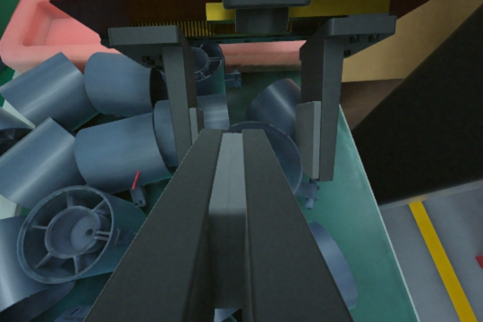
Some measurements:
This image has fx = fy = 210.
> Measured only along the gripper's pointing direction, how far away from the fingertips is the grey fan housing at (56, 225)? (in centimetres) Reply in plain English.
To be level with the grey fan housing at (56, 225), the gripper must still advance 3.5 centimetres.
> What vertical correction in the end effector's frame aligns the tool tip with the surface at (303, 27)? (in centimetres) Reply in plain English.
The TCP, moving up or down in the gripper's own frame to center on the surface at (303, 27), needs to go 4.7 centimetres up.
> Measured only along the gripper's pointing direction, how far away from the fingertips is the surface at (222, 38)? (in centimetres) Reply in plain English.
To be level with the surface at (222, 38), the gripper must still advance 5.9 centimetres.
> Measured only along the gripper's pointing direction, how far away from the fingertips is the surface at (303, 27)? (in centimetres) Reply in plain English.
To be level with the surface at (303, 27), the gripper must still advance 6.3 centimetres.
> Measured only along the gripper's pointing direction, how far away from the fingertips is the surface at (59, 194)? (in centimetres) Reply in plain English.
To be level with the surface at (59, 194), the gripper must still advance 4.5 centimetres.
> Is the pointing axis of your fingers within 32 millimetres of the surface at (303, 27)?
No.
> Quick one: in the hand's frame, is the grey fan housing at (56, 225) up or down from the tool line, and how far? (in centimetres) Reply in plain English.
The up/down offset of the grey fan housing at (56, 225) from the tool axis, in the gripper frame, is 5.9 centimetres down.
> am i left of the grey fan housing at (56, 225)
No.
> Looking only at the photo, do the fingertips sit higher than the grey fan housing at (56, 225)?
Yes.
